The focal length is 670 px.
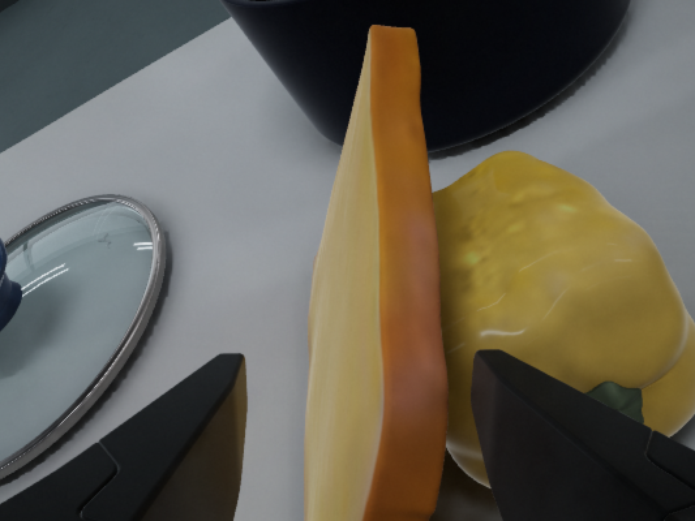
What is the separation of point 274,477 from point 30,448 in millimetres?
117

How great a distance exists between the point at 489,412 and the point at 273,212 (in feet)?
0.741

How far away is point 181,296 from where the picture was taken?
308mm

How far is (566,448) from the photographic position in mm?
77

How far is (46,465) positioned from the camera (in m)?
0.280

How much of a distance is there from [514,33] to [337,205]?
0.315ft

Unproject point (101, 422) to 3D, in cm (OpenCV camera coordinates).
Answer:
(-10.3, 6.8, 28.1)

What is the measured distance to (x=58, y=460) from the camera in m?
0.279

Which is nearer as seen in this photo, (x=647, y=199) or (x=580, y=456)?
(x=580, y=456)

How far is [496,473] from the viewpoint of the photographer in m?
0.098

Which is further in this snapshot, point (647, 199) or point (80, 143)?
point (80, 143)

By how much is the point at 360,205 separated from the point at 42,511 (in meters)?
0.113

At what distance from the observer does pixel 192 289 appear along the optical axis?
0.307 meters

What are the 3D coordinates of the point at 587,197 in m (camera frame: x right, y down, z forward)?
(0.059, -0.015, 0.164)

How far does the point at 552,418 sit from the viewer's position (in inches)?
3.18

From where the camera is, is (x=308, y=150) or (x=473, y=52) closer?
(x=473, y=52)

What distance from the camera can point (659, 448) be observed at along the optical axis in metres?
0.073
